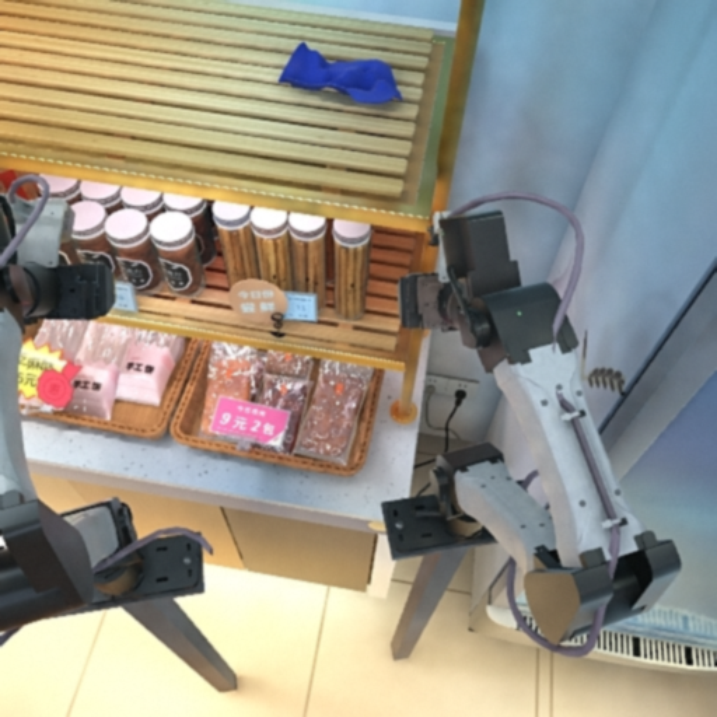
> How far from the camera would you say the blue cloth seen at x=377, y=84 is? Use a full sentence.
From the lens, the blue cloth seen at x=377, y=84 is about 89 cm away.
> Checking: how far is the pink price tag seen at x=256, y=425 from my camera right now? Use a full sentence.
The distance from the camera to the pink price tag seen at x=256, y=425 comes out to 129 cm.
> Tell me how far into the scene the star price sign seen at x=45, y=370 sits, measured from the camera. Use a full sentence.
The star price sign seen at x=45, y=370 has a depth from the camera of 129 cm.
